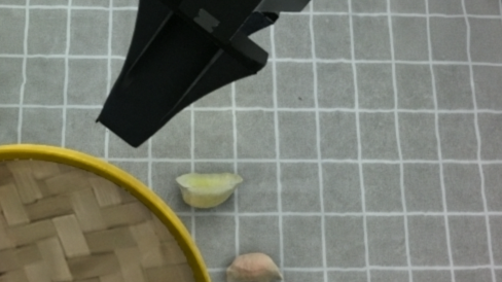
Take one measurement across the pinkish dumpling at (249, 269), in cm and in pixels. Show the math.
Actual size ≈ 4.3 cm
Endpoints: (227, 269), (278, 269)
Apparent size = 278 - 227 = 51 px
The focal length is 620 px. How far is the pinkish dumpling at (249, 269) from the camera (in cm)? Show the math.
Depth = focal length · actual size / apparent size = 620 · 4.3 / 51 = 52.3 cm
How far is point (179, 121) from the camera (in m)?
0.565
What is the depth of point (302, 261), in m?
0.547
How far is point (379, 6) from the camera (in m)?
0.607
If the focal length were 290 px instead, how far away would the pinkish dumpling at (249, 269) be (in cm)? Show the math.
Depth = focal length · actual size / apparent size = 290 · 4.3 / 51 = 24.5 cm
